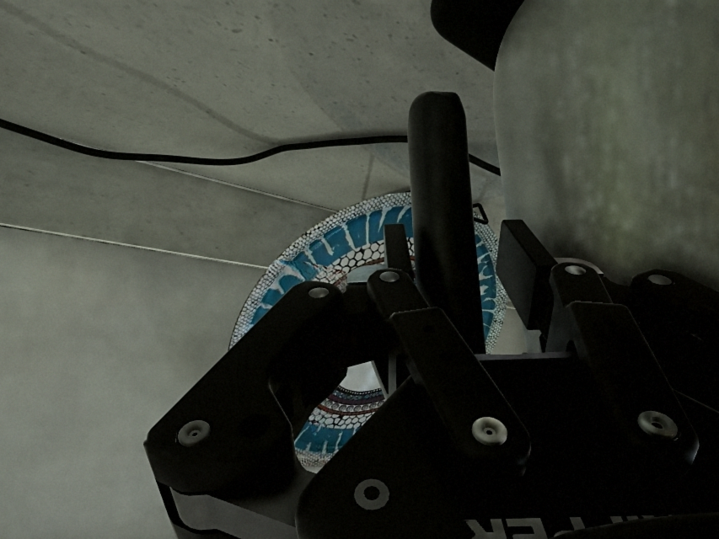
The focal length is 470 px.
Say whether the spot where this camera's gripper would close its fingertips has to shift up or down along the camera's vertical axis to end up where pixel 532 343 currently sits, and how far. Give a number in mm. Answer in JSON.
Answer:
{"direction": "down", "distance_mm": 36}

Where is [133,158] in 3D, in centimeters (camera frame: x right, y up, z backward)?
(-20.5, 10.1, -43.2)

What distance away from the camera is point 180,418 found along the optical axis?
0.082m

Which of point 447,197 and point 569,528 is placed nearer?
point 569,528

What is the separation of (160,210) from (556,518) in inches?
23.01

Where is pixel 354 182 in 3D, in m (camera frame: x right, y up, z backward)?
(-0.006, 0.106, -0.574)

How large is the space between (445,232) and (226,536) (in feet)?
0.326

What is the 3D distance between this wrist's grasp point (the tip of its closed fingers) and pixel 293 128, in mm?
306

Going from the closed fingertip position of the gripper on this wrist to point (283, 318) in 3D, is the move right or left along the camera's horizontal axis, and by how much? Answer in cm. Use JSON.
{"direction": "left", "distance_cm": 5.0}

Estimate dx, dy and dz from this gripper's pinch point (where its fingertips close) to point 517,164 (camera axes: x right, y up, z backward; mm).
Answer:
(26, 31, -8)

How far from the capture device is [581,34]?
14.7 centimetres

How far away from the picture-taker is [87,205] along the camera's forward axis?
53.0 cm

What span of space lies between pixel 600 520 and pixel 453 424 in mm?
23

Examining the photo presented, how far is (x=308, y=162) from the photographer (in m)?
0.522

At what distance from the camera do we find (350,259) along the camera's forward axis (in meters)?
0.582

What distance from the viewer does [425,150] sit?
0.501 ft

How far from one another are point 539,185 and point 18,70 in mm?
411

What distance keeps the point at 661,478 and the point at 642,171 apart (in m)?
0.093

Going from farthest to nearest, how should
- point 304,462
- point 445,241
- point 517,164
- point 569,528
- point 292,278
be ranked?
1. point 304,462
2. point 292,278
3. point 517,164
4. point 445,241
5. point 569,528

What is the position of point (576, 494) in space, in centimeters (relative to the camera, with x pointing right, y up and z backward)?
(3.2, -3.3, -6.9)

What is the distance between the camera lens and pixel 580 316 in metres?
0.098

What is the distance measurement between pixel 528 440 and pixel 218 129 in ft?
1.453

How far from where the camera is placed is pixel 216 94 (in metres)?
0.383

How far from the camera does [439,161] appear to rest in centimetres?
14.9

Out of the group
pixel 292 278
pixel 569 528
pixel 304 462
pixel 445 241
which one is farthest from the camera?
pixel 304 462

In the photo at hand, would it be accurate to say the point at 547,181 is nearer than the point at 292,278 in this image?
Yes

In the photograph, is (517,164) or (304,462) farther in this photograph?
(304,462)
